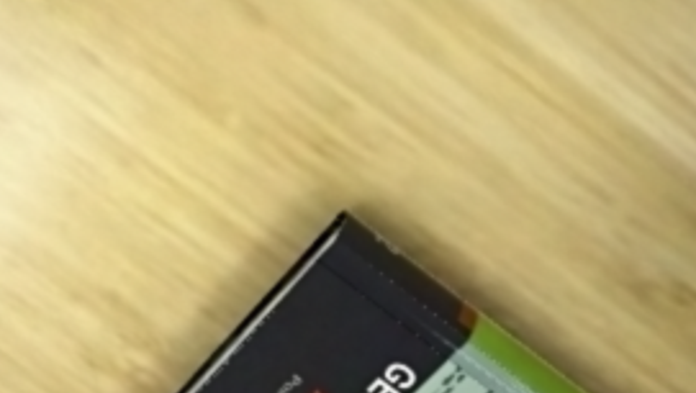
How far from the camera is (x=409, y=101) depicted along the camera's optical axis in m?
0.490

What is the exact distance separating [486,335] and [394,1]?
13.4cm

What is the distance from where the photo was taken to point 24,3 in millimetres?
485

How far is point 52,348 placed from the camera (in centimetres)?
54.0

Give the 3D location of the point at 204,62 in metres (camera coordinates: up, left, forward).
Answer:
(0.052, 0.056, 0.489)

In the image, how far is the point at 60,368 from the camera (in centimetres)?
54.4

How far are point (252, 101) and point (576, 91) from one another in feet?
0.400

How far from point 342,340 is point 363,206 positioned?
54 millimetres

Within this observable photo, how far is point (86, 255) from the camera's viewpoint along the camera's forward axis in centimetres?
52.3

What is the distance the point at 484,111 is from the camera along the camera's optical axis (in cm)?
48.9

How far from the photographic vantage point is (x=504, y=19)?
0.476m

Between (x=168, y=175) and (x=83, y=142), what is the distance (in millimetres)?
37

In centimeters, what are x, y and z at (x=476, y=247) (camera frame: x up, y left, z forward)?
(-2.1, -5.0, 51.0)

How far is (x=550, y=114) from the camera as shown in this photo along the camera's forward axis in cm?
48.8

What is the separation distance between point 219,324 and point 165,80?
10.9 cm

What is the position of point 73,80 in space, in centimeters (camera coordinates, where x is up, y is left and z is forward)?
(4.7, 11.0, 49.5)

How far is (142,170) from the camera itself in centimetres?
50.7
